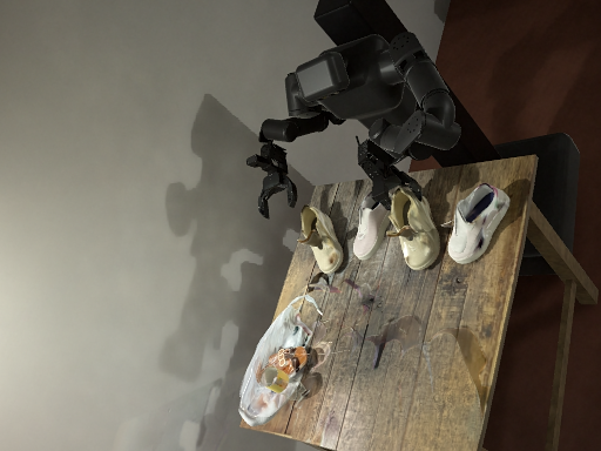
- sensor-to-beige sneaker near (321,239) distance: 7.1 feet
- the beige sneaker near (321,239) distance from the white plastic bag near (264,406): 1.9 feet
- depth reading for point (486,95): 11.1 feet
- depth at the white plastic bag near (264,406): 6.5 feet
